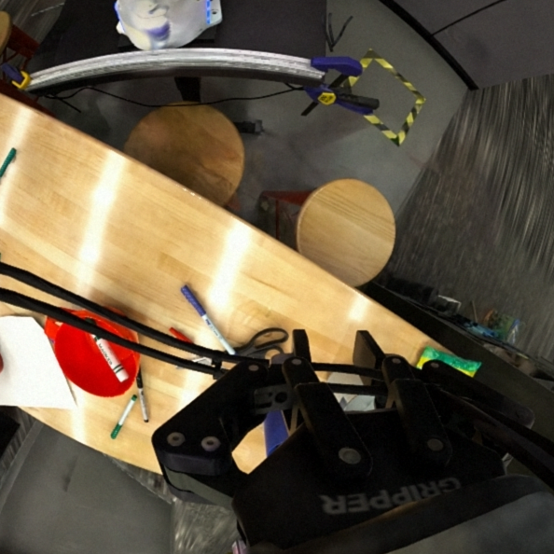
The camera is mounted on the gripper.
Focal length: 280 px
Operator: I want to know how far the wooden stool located at 355,221 is from the camera.
1. 154cm
2. 304cm
3. 78cm
4. 39cm
Robot: 3
Operator: Which one is more in the foreground, the marker located at 122,371 or the scissors located at 264,348?
1. the scissors
2. the marker
Robot: 2
Operator: What's the camera depth reading for point 18,166?
1. 29cm
2. 8cm
3. 58cm
4. 15cm
Robot: 1
Operator: depth check: point 486,441 vs point 311,302, which is farther
1. point 486,441
2. point 311,302
Robot: 2
Operator: Now find how far the wooden stool located at 355,221 is from the marker located at 122,371.
1. 46cm
2. 69cm
Robot: 2
Operator: what is distance between point 128,311 and the scissors located at 264,348
1. 23cm
2. 13cm
3. 43cm
4. 80cm
Robot: 1
Operator: Kindly provide the distance between point 18,166 and point 163,187.
1. 3cm
2. 6cm
3. 28cm
4. 13cm
Robot: 3
